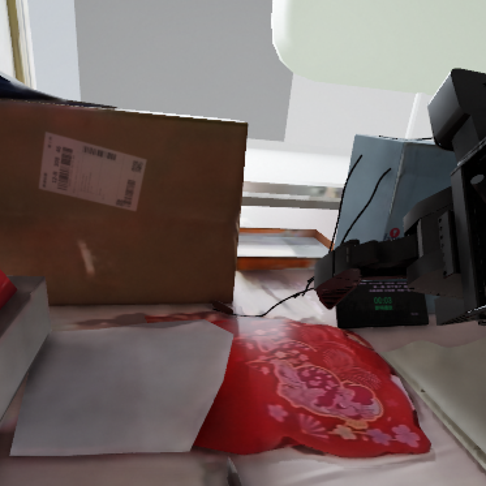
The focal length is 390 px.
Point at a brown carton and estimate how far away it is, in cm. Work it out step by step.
Position in the image: (59, 211)
Endpoints: (65, 305), (82, 107)
Size in pixels = √((82 - 65)² + (305 - 107)²) = 199 px
Real size ≈ 27.1 cm
Depth = focal length × real size / size in pixels = 390 × 27.1 / 199 = 53.1 cm
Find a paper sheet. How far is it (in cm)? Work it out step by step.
Position in the image: (86, 413)
Endpoints: (25, 391), (221, 384)
Size in pixels = √((221 - 25)² + (391 - 384)²) = 196 px
Real size ≈ 19.7 cm
Depth = focal length × real size / size in pixels = 390 × 19.7 / 196 = 39.2 cm
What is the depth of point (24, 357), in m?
0.392
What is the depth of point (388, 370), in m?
0.477
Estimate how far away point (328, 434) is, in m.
0.373
